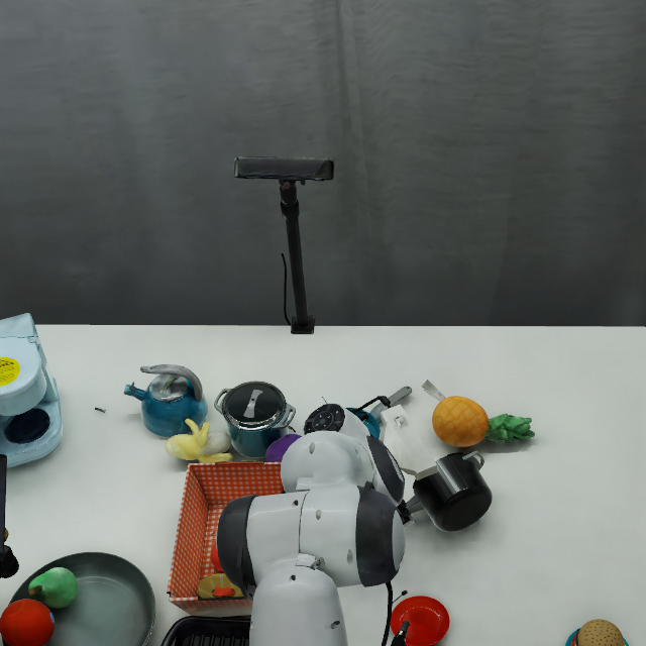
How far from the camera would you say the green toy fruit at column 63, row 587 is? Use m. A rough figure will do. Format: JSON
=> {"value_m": 2.0}
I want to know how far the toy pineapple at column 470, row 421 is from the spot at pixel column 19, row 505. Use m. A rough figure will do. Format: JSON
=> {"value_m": 0.8}
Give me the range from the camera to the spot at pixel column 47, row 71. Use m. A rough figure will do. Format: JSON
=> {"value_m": 2.6}
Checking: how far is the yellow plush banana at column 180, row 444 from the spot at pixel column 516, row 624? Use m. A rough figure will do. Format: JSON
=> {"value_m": 0.7}
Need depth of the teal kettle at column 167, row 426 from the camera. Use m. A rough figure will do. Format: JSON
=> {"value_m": 2.3}
